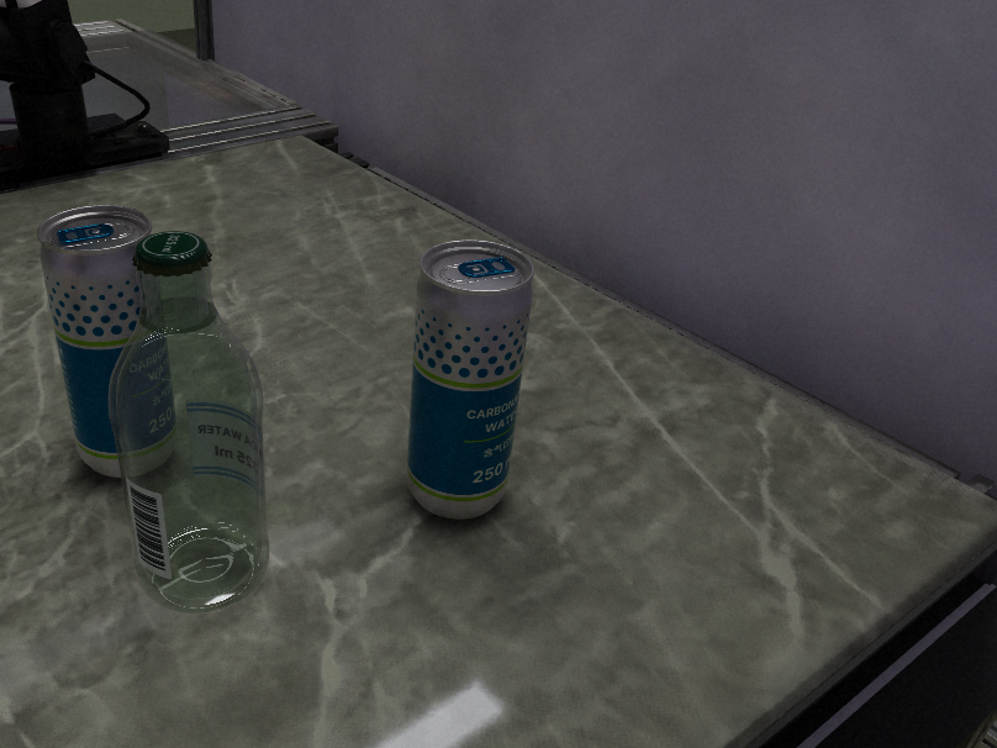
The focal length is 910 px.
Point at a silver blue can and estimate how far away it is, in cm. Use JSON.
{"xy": [483, 335], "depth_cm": 40.2}
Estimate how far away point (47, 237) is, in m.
0.43
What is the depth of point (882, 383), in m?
0.56
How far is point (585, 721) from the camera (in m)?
0.37
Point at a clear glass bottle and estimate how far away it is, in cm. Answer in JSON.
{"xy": [184, 556], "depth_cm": 38.3}
